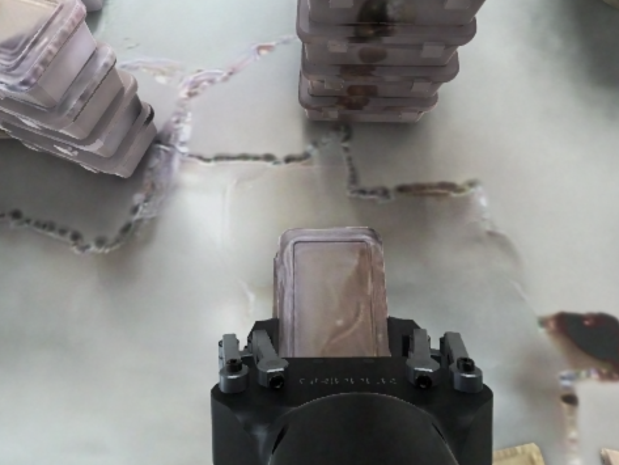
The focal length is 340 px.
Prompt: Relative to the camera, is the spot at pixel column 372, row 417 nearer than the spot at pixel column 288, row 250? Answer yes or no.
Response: yes

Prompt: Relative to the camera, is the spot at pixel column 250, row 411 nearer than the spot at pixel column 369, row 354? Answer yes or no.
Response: yes

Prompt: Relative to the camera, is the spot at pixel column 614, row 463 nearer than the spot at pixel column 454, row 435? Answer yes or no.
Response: no

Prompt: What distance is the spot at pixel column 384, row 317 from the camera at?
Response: I'd say 20.5 cm.

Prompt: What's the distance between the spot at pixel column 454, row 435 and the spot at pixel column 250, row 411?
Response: Close to 5.9 cm.

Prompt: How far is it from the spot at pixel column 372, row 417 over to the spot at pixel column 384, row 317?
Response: Approximately 13.3 cm.

